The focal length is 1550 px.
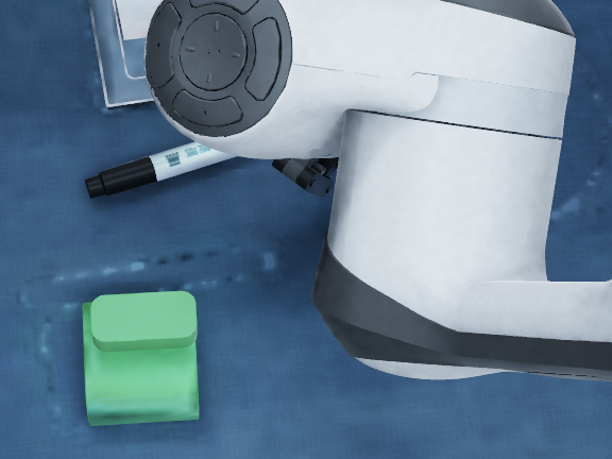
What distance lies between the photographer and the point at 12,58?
0.991 metres

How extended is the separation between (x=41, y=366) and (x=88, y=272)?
0.064 m

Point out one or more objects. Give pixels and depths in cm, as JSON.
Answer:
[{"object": "green toy block", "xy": [152, 340], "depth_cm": 86.6}]

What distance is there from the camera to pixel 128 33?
3.273 feet

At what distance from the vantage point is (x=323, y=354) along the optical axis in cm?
92.6

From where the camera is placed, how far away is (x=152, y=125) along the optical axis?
0.978 meters

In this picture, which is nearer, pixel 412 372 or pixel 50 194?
pixel 412 372

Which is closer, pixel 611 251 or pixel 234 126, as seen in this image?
pixel 234 126

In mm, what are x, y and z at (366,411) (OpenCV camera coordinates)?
(35, 108, 914)

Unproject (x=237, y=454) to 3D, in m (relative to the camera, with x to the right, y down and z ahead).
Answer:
(-0.040, 0.131, 0.900)

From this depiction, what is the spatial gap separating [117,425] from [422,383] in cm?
18.2

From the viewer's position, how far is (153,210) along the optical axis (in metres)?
0.956

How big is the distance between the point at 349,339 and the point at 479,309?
7.5 cm

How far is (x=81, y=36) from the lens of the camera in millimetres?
1000

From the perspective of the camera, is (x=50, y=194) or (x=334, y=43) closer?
(x=334, y=43)

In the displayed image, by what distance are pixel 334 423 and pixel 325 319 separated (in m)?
0.249

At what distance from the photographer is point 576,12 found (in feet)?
3.376

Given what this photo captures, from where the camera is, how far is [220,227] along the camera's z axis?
0.954 meters
